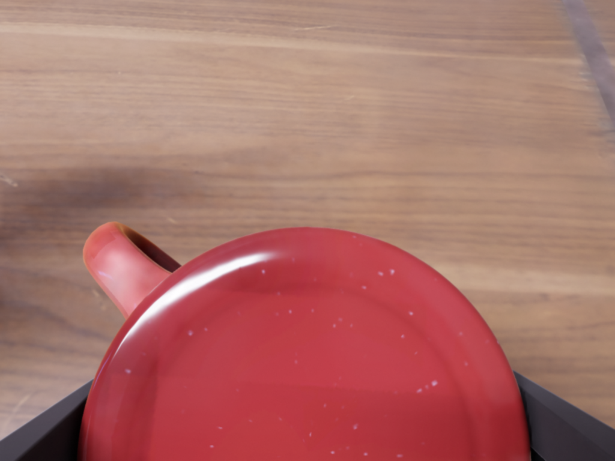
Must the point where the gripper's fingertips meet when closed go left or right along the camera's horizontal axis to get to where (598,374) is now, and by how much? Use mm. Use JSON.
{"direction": "right", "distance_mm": 135}

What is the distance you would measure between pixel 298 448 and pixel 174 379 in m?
0.025

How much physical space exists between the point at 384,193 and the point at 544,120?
12.2 centimetres

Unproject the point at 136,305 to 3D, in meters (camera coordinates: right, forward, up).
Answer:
(-0.036, 0.100, -0.016)

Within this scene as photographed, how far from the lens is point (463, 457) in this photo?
86 millimetres

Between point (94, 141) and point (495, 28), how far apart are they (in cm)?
28.6

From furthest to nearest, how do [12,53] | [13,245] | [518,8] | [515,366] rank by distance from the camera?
1. [518,8]
2. [12,53]
3. [13,245]
4. [515,366]

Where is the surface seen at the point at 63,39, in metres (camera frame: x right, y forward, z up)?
(-0.165, 0.324, 0.129)

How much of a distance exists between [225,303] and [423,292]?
0.121ft

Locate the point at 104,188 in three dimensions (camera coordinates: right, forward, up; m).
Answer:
(-0.112, 0.264, 0.023)

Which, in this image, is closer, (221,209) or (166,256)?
(166,256)

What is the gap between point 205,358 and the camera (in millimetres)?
87

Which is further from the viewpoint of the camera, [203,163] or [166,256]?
[203,163]

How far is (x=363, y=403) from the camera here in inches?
3.42

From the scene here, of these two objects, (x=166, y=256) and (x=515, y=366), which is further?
(x=515, y=366)

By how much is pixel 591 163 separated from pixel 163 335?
286 mm

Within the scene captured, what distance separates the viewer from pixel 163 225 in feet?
0.830

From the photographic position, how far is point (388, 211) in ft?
0.863

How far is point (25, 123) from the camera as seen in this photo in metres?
0.285

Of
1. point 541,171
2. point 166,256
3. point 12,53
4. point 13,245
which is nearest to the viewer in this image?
point 166,256

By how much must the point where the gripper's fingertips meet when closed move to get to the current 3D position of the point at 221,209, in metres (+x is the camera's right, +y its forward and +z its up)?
(-0.046, 0.152, 0.047)

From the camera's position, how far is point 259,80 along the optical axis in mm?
311

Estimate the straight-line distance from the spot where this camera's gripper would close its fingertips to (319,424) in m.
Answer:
0.022

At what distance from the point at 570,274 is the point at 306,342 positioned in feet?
0.689

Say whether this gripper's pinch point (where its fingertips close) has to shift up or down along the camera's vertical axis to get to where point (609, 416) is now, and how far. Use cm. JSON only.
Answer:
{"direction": "down", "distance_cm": 4.6}

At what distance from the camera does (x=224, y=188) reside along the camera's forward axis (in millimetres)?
267

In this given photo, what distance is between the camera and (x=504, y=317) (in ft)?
0.768
